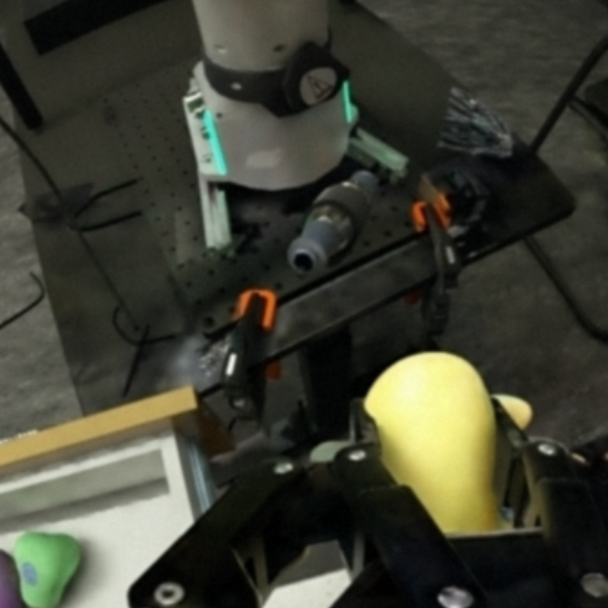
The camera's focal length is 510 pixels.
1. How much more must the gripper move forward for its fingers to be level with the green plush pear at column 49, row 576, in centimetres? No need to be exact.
14 centimetres
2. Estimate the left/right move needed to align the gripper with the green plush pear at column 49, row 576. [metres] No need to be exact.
0.28 metres left
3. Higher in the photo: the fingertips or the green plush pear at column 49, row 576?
the fingertips
